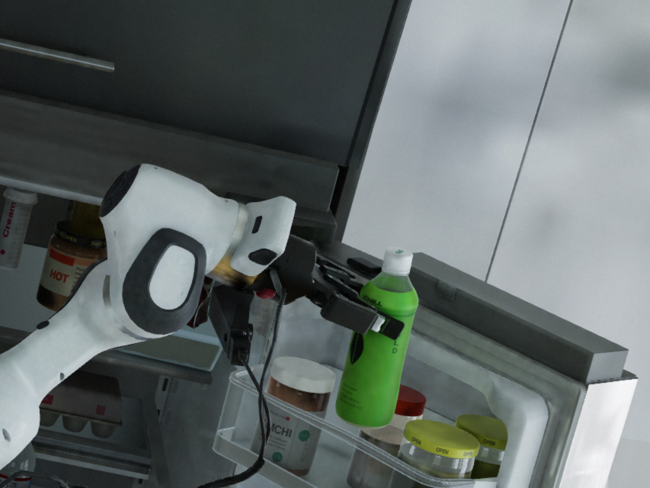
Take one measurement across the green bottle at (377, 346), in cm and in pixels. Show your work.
Actual size: about 17.7 cm
Opposite edges: (360, 427), (394, 273)
Apparent size = sqrt((394 - 360)^2 + (427 - 273)^2) = 158 px
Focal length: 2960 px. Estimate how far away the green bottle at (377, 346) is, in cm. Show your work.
Distance = focal length * actual size / apparent size = 2960 * 17.7 / 158 = 331.6 cm
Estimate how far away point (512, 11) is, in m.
3.964
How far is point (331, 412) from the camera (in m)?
3.551
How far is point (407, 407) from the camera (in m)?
3.371
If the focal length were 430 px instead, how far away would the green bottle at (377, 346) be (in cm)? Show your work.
Distance = focal length * actual size / apparent size = 430 * 17.7 / 158 = 48.2 cm
